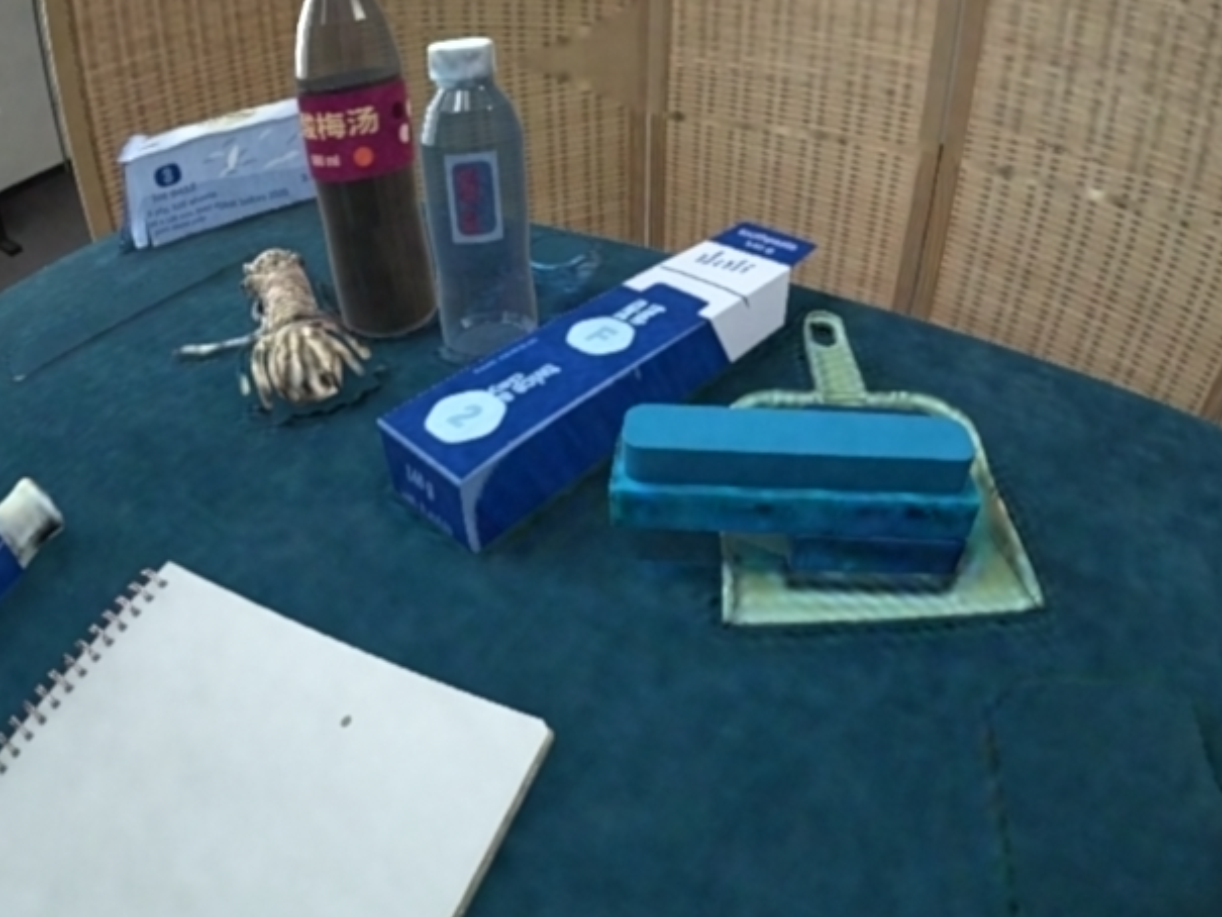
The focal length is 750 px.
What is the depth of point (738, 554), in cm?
29.3
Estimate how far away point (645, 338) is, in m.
0.354
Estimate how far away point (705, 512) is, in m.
0.269
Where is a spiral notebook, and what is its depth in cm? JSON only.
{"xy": [196, 768], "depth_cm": 19.9}
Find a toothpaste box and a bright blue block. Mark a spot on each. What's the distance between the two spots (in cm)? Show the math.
Toothpaste box: at (542, 384), depth ≈ 32.1 cm
Bright blue block: at (808, 481), depth ≈ 26.3 cm
Gap in the image plane ≈ 11.0 cm
Depth gap = 32.1 − 26.3 = 5.8 cm
Distance = √(gap in the image plane² + depth gap²) = √(11.0² + 5.8²) = 12.4 cm
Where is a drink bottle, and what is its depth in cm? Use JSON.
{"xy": [338, 25], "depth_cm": 31.9}
